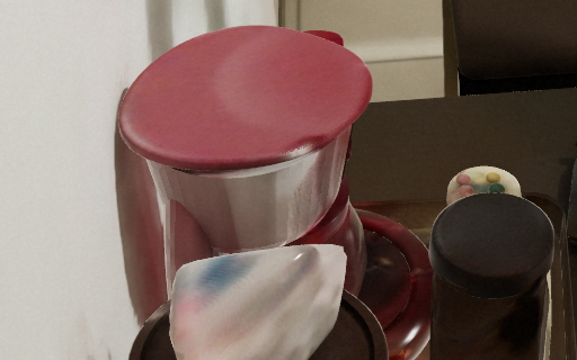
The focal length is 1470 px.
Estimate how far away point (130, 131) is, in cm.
105.0
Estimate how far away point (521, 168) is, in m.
1.342
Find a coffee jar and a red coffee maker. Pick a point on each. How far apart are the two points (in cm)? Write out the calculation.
Coffee jar: pixel (472, 250), depth ~ 101.7 cm
Red coffee maker: pixel (222, 133), depth ~ 103.9 cm
Gap in the image plane ~ 19.2 cm
Depth gap = 103.9 - 101.7 = 2.2 cm
Distance = sqrt(gap in the image plane**2 + depth gap**2) = sqrt(19.2**2 + 2.2**2) = 19.3 cm
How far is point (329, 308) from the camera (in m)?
0.910
